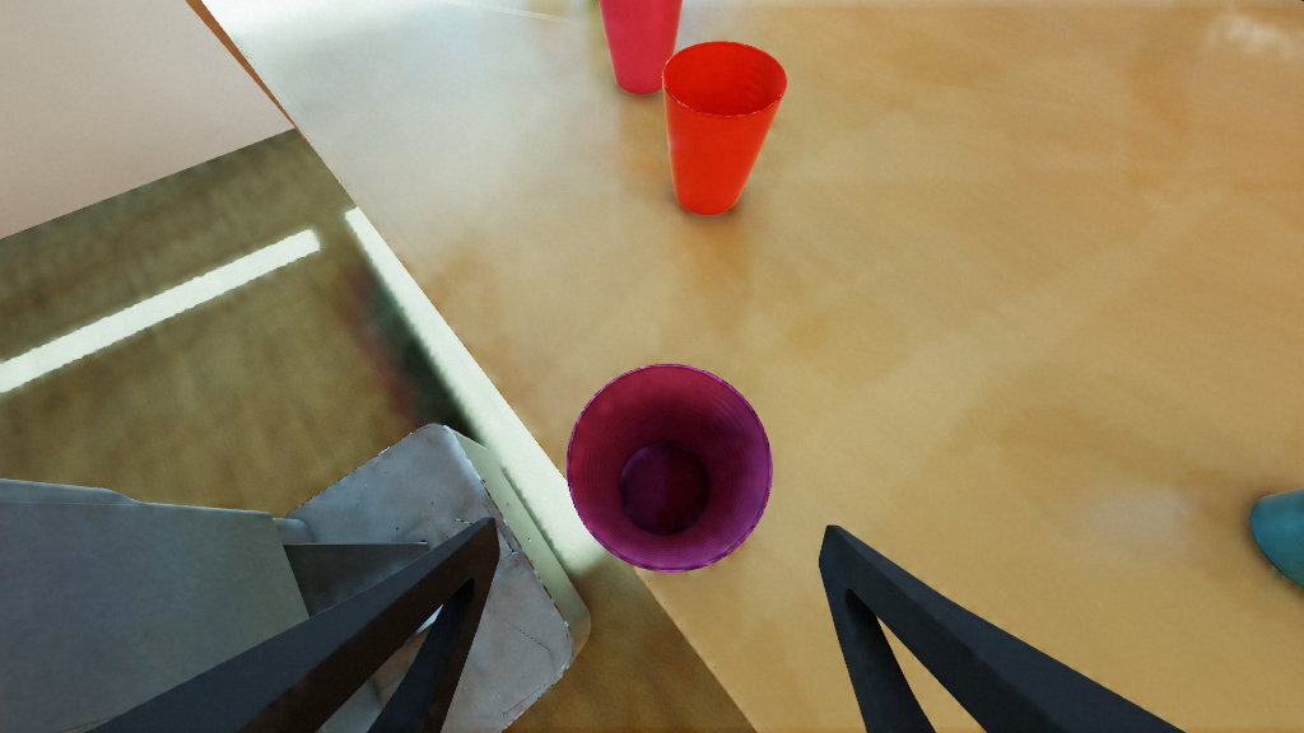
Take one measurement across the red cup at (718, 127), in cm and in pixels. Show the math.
Physical size ≈ 6.8 cm
Edge pixels: (664, 105), (762, 145)
Apparent size = √((762 − 664)² + (145 − 105)²) = 106 px
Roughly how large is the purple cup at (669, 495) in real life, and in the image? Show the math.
Physical size ≈ 7.7 cm
Edge pixels: (669, 363), (669, 572)
Apparent size = 572 − 363 = 209 px
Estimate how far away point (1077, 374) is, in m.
0.253
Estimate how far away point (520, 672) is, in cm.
59.7
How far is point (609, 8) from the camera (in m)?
0.311
